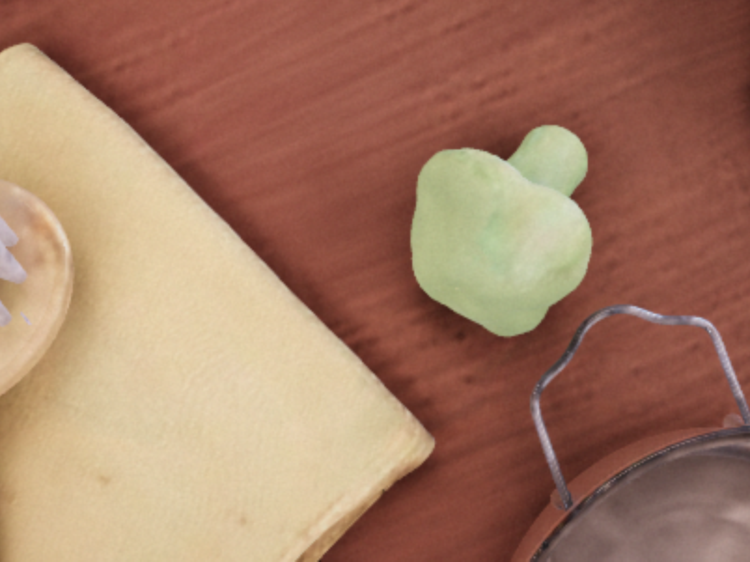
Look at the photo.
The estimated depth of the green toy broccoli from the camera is 0.132 m.
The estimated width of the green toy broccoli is 0.032 m.
